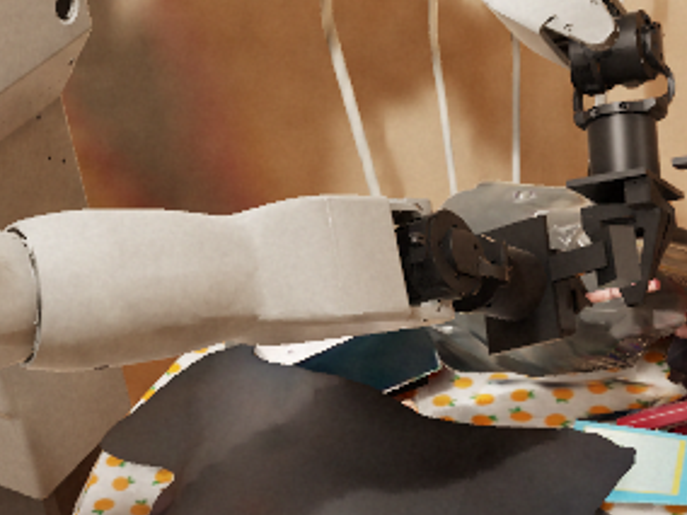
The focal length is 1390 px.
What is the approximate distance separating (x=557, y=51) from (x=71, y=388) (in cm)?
58.3

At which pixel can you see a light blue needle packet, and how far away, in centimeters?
(683,475), 116.8 centimeters

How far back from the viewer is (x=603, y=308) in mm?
1307

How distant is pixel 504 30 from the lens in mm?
2162

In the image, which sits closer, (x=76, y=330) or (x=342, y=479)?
(x=76, y=330)

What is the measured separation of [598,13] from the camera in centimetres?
120.2

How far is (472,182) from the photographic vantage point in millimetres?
2302

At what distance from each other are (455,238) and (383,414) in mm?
223

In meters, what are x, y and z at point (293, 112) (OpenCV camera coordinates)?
(-0.078, -0.226, 2.184)

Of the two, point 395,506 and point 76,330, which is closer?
point 76,330

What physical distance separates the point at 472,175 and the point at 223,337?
4.593ft

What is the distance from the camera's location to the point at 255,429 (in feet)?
3.92

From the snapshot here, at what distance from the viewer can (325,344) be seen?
4.138 ft

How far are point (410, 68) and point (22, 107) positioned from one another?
1028 millimetres

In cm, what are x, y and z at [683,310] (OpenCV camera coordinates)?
(30.5, 4.9, 130.6)

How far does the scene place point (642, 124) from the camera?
1.19 metres

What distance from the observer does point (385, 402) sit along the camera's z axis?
120.3 cm
